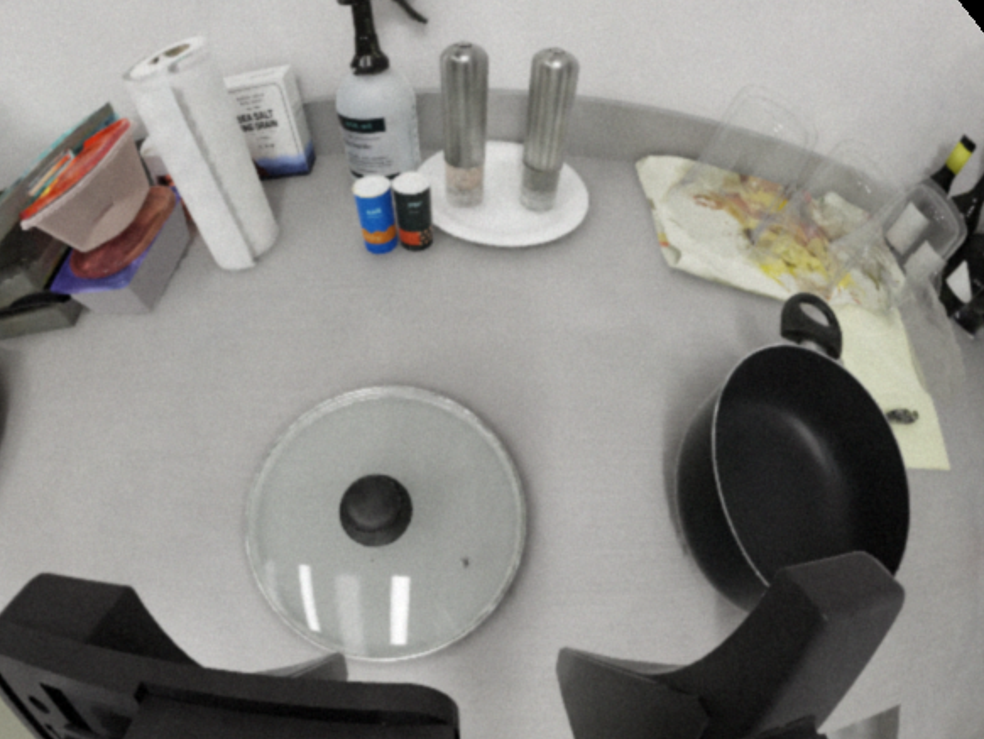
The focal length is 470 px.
Quick one: in the hand's frame, is the black small shaker located at x=415, y=210 up or down from the tool line, and how far in cm? Reply in plain English. Target offset 16.4 centimeters up.
If the gripper moves 40 centimeters in the direction it points, is it still short of the black pot located at x=754, y=496, or not? No
Tell me if the tool tip is pointed at the glass lid located at x=389, y=489 with no more than 3.5 centimeters of miss. No
how much left or right till im lined up with the black small shaker located at x=415, y=210
Report lengths in cm. Reply in plain English. Roughly 2.9 centimeters to the left for the black small shaker located at x=415, y=210.
Is pixel x=418, y=327 inside 21 centimeters of the manipulator's finger tips? No
